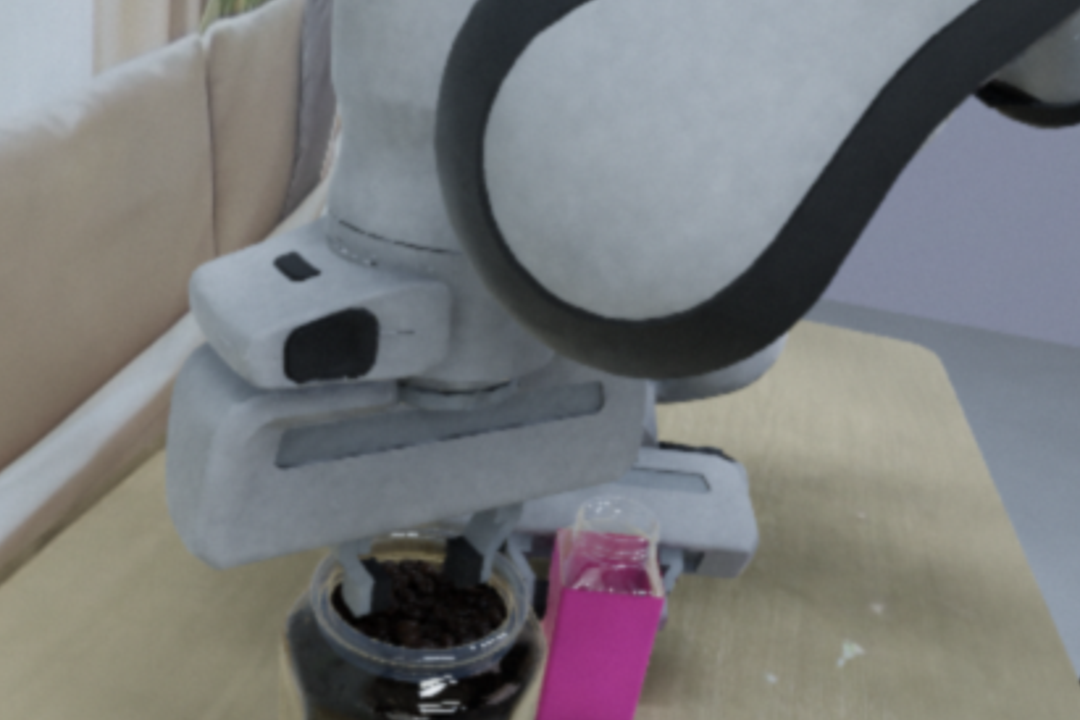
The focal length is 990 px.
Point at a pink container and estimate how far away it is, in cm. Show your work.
Position in the image: (610, 645)
Edges: (547, 607), (656, 627)
Size in pixels = sqrt((656 - 547)**2 + (627 - 607)**2) = 111 px
Physical size ~ 5.9 cm
Distance = focal length * physical size / size in pixels = 990 * 5.9 / 111 = 52.6 cm
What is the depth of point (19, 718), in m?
0.513
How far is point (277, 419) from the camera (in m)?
0.326
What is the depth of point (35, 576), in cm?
61.0
